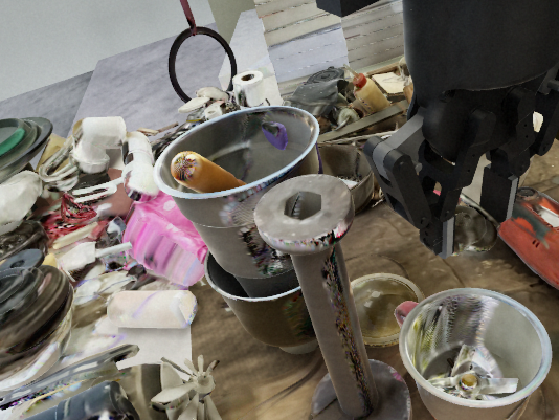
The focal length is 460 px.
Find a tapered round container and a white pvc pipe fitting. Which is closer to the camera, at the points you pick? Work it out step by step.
Tapered round container: at (517, 351), depth ≈ 40.3 cm
White pvc pipe fitting: at (247, 86), depth ≈ 69.4 cm
Comparison: 40.3 < 69.4
Answer: tapered round container
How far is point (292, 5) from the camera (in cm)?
91.1
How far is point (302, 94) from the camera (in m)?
0.882
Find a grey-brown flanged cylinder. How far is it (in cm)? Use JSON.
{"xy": [369, 395], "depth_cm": 40.6}
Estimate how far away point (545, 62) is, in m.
0.197
